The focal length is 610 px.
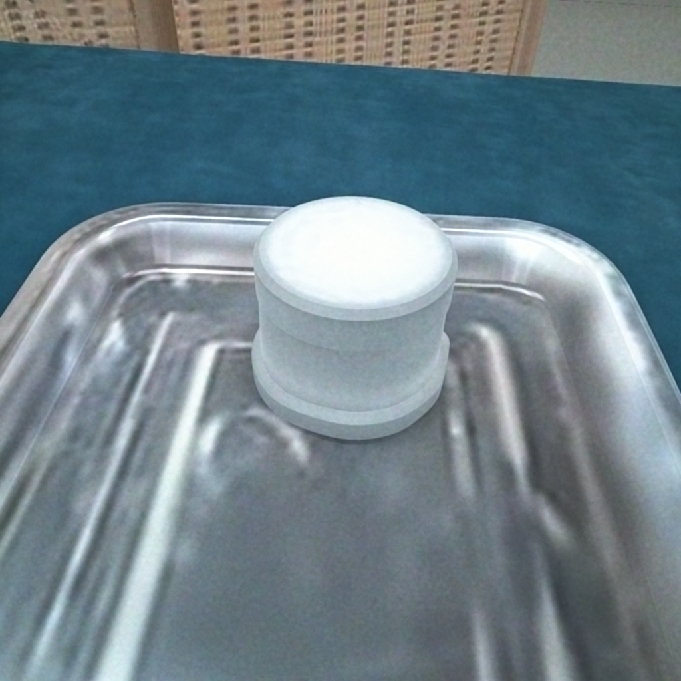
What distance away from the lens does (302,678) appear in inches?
4.89

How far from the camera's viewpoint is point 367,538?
147 mm

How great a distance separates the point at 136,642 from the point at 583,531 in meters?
0.106

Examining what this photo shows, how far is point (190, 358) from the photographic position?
0.189 meters

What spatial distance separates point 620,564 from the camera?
0.143 metres

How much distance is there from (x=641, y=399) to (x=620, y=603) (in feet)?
0.172

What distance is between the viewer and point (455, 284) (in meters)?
0.218

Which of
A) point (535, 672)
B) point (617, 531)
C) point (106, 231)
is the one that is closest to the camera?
point (535, 672)

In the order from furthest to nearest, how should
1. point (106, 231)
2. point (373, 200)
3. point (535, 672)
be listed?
point (106, 231) → point (373, 200) → point (535, 672)

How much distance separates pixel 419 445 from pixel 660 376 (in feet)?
0.221

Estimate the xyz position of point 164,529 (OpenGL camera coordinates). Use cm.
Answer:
(-4.2, -4.5, -14.7)

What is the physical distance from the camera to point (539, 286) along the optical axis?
8.40 inches

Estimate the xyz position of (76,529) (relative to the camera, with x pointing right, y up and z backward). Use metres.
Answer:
(-0.063, -0.045, -0.146)

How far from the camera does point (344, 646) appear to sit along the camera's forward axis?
0.129 m

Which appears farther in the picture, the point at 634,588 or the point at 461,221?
the point at 461,221

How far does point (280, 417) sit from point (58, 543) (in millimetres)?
63

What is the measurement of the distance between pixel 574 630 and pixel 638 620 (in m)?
0.015

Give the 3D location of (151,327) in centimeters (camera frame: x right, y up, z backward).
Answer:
(-6.1, 0.4, -19.8)

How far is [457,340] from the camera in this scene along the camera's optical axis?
198 mm

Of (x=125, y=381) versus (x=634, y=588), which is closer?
(x=634, y=588)

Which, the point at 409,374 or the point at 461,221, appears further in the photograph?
the point at 461,221

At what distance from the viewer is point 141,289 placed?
0.212m

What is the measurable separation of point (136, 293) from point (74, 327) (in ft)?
0.091
